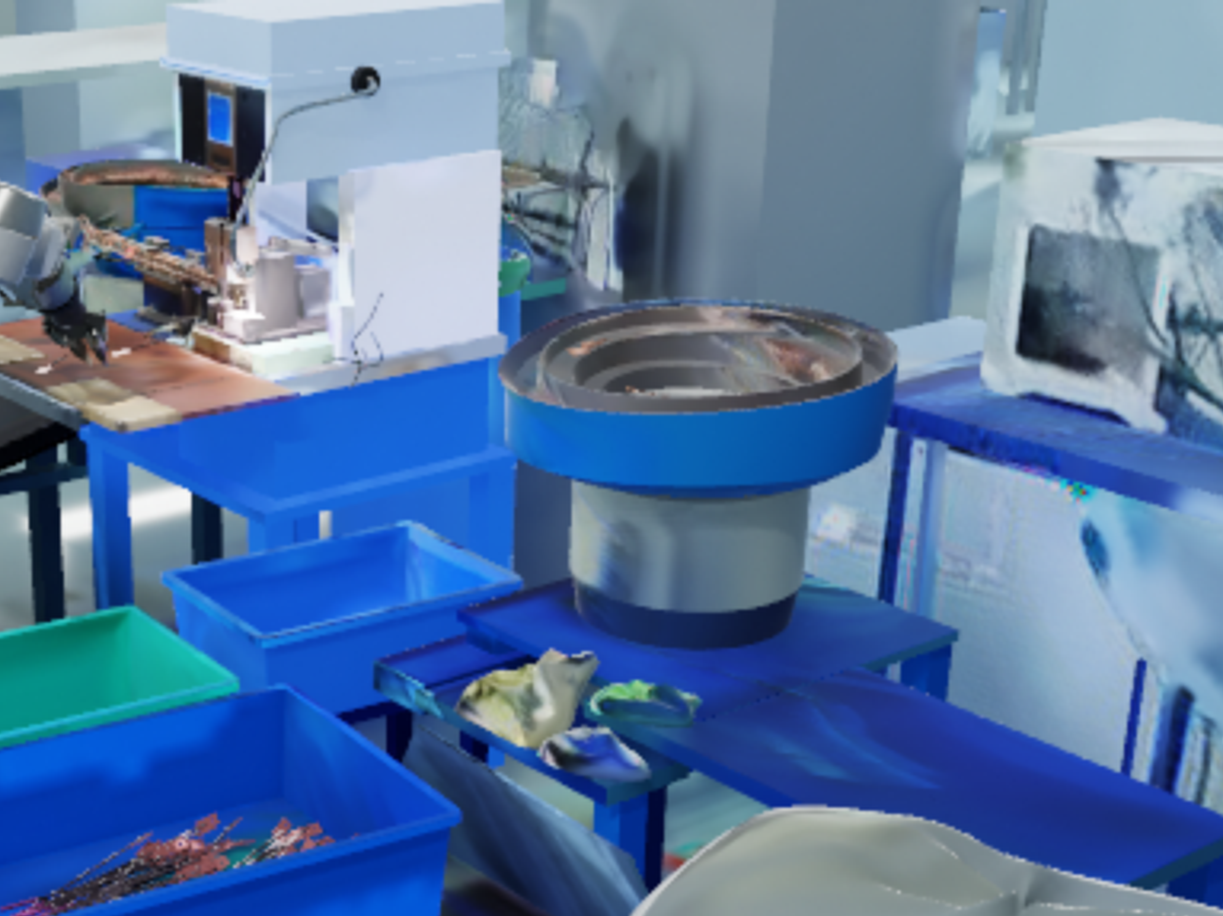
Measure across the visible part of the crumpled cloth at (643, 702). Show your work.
True span ≈ 11.9 cm
Endpoints: (597, 694), (695, 711)
Apparent span = √((695 - 597)² + (711 - 694)²) = 99 px
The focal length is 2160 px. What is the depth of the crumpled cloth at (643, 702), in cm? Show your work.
Distance = focal length × true span / apparent span = 2160 × 11.9 / 99 = 259.6 cm
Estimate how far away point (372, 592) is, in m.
3.29
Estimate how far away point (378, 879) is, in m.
2.40
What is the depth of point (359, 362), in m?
3.23
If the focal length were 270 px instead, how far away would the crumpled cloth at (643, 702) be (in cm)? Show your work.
Distance = focal length × true span / apparent span = 270 × 11.9 / 99 = 32.5 cm
